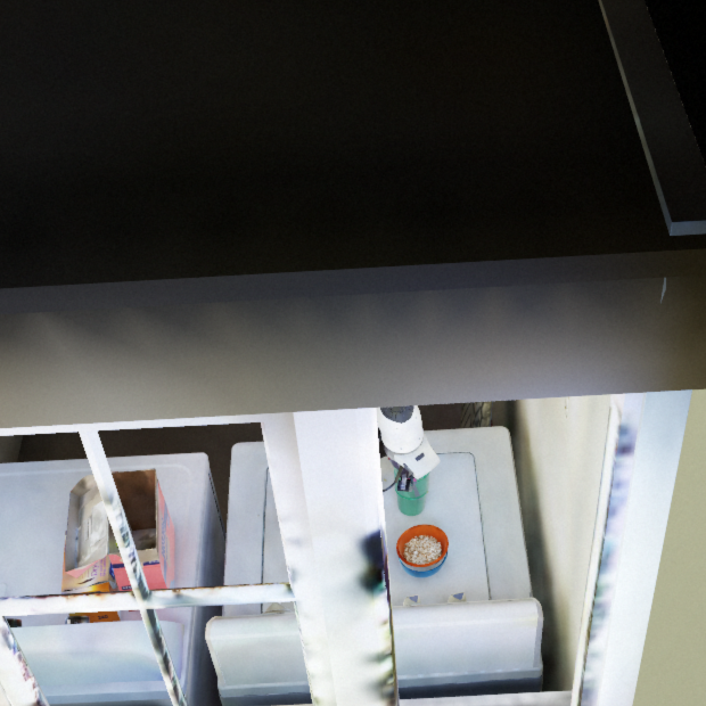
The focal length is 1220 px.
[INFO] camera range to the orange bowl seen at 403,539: 2.72 meters.
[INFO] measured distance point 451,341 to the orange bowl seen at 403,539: 1.28 meters.
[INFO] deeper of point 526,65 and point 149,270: Point 526,65.
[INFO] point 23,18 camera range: 1.85 meters.
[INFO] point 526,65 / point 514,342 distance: 0.41 meters.
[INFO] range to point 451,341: 1.51 meters.
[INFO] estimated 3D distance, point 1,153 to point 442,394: 0.65 meters.
